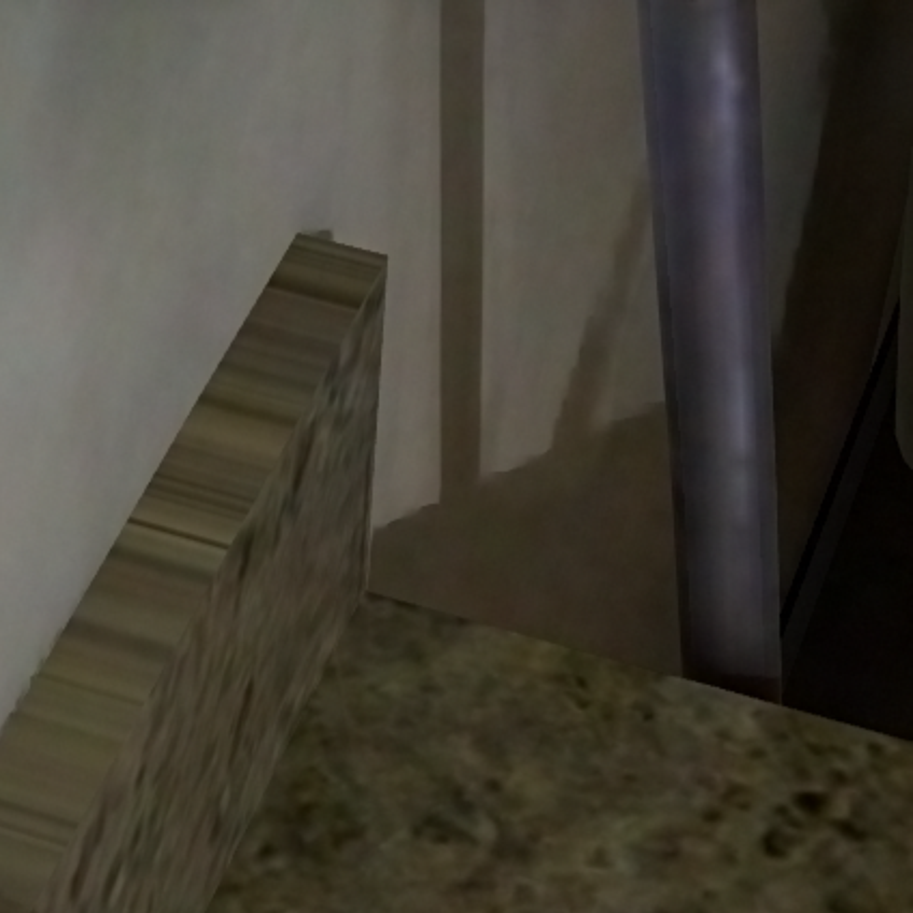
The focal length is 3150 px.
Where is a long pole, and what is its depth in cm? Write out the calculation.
Position in the image: (724, 375)
Endpoints: (661, 354), (770, 349)
Size in the image = √((770 - 661)² + (354 - 349)²) = 109 px
Real size ≈ 1.8 cm
Distance = focal length · real size / size in the image = 3150 · 1.8 / 109 = 52.0 cm
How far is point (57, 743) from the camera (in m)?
0.434
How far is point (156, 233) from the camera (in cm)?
44.1
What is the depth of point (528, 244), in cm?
70.3
